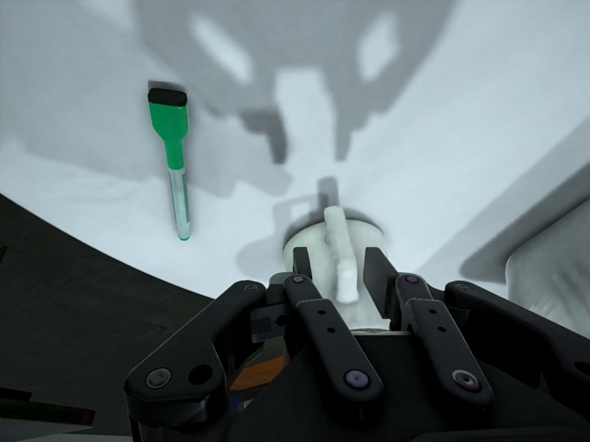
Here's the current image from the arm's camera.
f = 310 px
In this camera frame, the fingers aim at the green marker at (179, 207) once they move up.
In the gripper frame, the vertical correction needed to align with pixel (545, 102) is 3.4 inches up.
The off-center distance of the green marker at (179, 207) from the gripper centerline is 3.9 inches left.
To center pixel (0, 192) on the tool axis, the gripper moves 8.5 inches left and 1.2 inches up.
